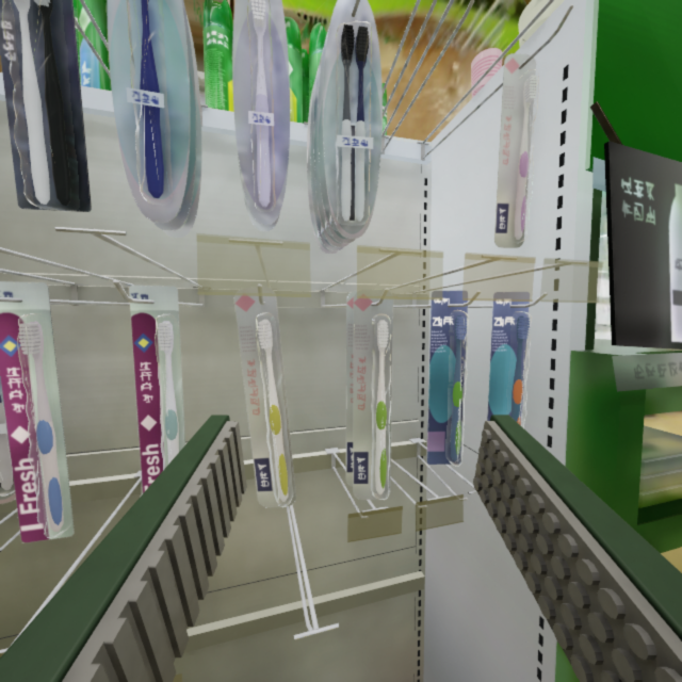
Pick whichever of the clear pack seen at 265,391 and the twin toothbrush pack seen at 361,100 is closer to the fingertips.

clear pack

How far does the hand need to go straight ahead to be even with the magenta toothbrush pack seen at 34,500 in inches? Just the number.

5.7

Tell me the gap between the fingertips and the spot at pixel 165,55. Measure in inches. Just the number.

14.3

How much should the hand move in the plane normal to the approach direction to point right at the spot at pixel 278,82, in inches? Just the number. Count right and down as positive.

[-2.6, -8.0]

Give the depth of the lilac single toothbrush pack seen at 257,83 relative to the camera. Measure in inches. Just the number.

10.7

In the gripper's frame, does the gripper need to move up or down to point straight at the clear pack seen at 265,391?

down

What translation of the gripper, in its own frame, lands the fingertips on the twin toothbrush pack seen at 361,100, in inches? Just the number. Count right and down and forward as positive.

[0.6, -7.6, 11.7]

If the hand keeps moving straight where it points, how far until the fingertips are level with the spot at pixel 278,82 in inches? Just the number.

11.3

